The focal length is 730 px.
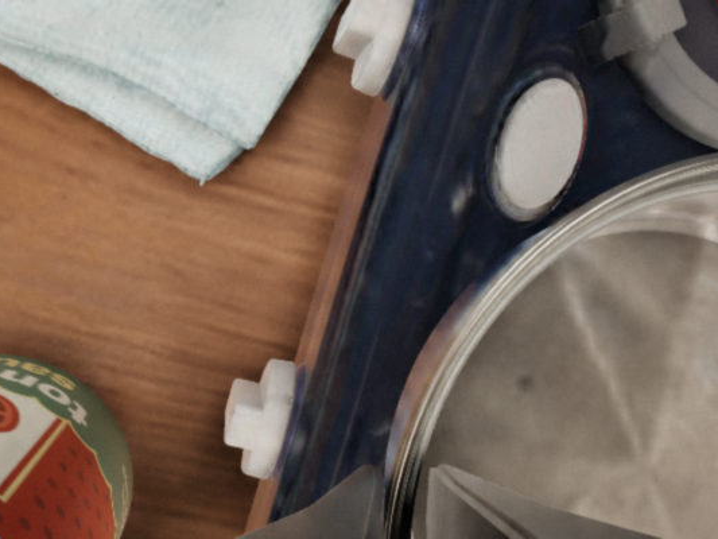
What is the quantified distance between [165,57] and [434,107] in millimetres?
65

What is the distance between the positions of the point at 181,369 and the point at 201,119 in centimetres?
6.3

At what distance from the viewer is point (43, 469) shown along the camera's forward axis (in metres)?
0.130

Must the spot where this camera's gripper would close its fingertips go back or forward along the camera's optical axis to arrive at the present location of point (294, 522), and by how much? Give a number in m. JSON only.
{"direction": "back", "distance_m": 0.047}

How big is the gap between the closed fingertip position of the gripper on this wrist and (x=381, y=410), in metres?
0.047

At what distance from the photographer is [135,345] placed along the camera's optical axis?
0.184m

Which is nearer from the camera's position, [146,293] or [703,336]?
[703,336]

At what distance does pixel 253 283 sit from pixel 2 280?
6.0 cm

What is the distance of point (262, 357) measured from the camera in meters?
0.190

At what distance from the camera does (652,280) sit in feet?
0.395

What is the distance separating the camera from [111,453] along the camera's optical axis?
0.547ft

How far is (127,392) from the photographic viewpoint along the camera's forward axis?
185 millimetres

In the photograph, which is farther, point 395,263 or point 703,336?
point 395,263

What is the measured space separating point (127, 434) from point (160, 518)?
24 mm

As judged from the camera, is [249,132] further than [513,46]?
Yes

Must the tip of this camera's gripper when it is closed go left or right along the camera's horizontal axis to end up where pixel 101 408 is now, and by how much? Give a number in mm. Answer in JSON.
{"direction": "left", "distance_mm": 68}

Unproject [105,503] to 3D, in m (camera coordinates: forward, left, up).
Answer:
(0.150, 0.052, -0.048)

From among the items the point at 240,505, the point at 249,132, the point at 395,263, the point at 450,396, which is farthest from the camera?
the point at 240,505

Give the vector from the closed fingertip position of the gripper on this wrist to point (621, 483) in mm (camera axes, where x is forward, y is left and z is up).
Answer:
(19, -38, -4)

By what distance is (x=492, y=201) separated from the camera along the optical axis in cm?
15.1

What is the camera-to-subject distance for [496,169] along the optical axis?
0.493ft

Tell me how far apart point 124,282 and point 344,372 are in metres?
0.066

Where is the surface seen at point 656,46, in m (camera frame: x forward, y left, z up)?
(0.151, -0.062, 0.046)

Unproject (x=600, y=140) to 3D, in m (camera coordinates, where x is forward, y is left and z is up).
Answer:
(0.157, -0.052, 0.028)

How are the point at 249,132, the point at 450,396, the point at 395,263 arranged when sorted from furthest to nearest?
the point at 249,132 → the point at 395,263 → the point at 450,396

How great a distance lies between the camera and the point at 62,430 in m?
0.149

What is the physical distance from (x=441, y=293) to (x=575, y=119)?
4.5 cm
